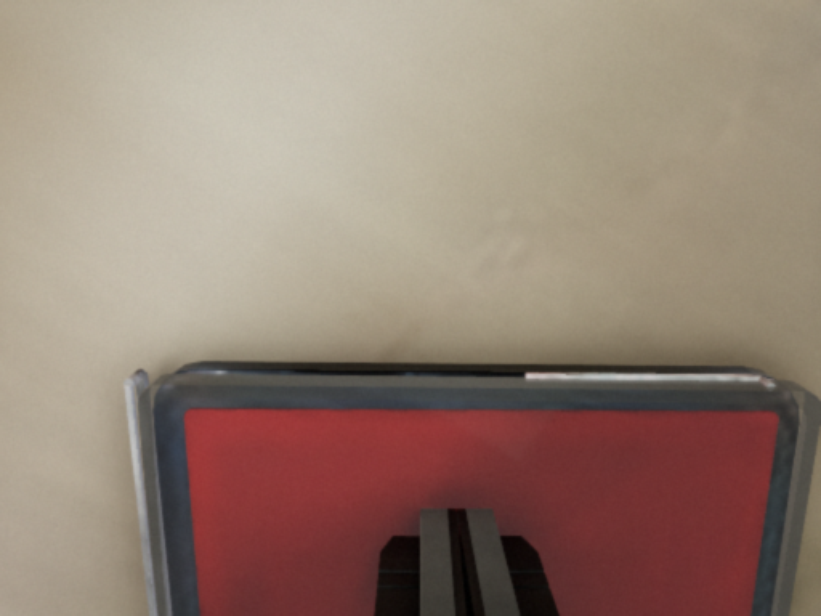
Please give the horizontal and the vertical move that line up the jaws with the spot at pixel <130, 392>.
5.9 cm to the left, 3.3 cm up

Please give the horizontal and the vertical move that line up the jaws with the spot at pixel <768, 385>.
5.7 cm to the right, 3.3 cm up

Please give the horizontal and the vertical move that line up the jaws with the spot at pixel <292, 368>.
3.1 cm to the left, 3.4 cm up

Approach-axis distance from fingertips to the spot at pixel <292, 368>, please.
1.6 cm

